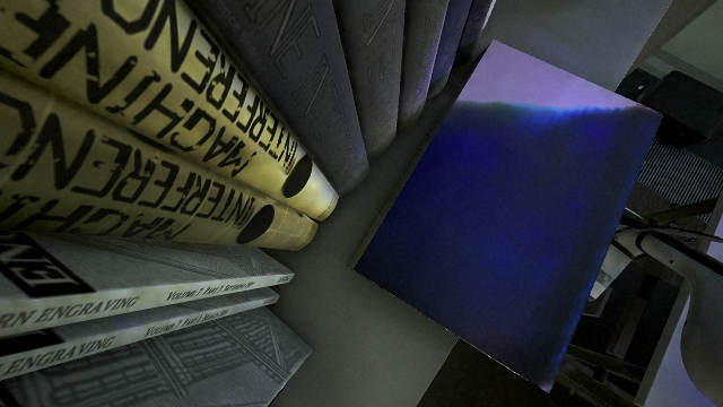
Give me the direct distance from the thick blue book seen at 566,163 to the surface at 253,303.
A. 20.0 inches B. 9.5 inches
B

Answer this for the image: the surface at 433,114 closer to the camera than the thick blue book seen at 566,163?
A. Yes B. No
B

Where along the depth axis is the surface at 240,81, counting from the camera?
A. 3.4 inches B. 5.2 inches
A

How far does the surface at 112,278 lie from the point of view of this shot?
A. 1.5 inches B. 0.7 inches C. 0.3 inches D. 3.2 inches
D

Which is nearer in depth, the surface at 473,398 or the surface at 253,303?
A. the surface at 473,398 B. the surface at 253,303
B

How far does the surface at 669,91 lie from the point of view of this shot?
A. 330.1 inches B. 104.1 inches C. 185.3 inches D. 58.4 inches
D

What's the distance from my viewpoint to the surface at 491,286?
A. 8.2 inches B. 16.7 inches
A

Estimate how far the surface at 112,278 lies from the surface at 669,91 in the physical scene.
A. 267.6 inches B. 85.3 inches C. 151.1 inches D. 474.0 inches
B

